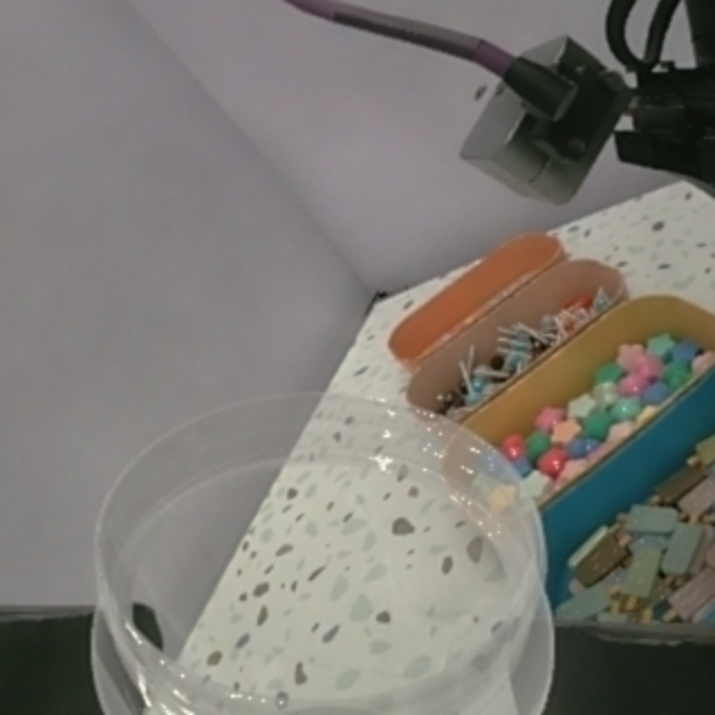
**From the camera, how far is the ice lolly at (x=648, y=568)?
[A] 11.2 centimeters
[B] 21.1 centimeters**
[B] 21.1 centimeters

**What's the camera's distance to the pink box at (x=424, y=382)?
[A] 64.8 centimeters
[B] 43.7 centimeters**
[B] 43.7 centimeters

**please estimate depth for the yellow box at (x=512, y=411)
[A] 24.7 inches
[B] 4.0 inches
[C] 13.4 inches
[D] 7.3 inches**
[C] 13.4 inches

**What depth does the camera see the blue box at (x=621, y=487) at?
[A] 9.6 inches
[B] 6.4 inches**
[A] 9.6 inches

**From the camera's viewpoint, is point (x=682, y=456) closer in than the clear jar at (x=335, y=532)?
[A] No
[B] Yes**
[A] No

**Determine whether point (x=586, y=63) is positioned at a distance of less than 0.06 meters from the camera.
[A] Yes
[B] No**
[B] No

